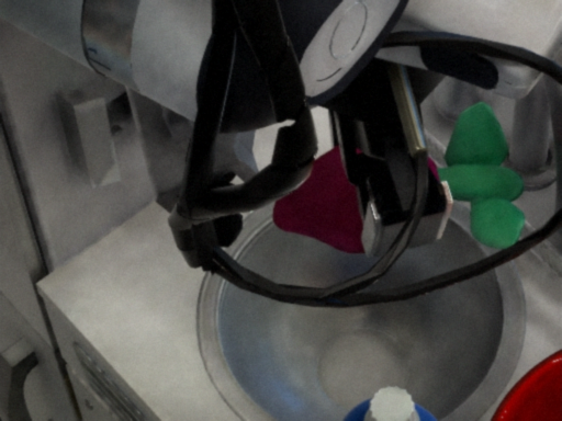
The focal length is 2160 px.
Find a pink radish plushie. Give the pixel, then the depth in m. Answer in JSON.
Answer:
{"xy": [476, 155], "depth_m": 0.994}

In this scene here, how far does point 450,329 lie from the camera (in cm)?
113.5

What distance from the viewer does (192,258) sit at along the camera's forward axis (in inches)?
30.87

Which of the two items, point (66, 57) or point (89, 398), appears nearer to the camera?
point (66, 57)

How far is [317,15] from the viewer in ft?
2.21

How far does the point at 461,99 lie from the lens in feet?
3.63

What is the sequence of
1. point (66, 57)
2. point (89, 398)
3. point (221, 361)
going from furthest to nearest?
1. point (89, 398)
2. point (221, 361)
3. point (66, 57)

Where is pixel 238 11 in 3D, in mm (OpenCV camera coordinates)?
(-13, -60, 648)

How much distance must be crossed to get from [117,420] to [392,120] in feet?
1.18

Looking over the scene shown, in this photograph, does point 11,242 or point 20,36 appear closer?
point 20,36

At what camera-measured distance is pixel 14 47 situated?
95.7 cm

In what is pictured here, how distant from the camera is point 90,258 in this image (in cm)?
111.3

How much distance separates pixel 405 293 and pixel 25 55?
0.22 metres

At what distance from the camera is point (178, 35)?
672mm

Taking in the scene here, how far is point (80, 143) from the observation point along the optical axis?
3.360 feet

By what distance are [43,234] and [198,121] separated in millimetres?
411

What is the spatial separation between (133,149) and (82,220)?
0.153ft

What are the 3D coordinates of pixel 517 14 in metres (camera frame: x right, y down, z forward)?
(0.086, -0.071, 0.784)
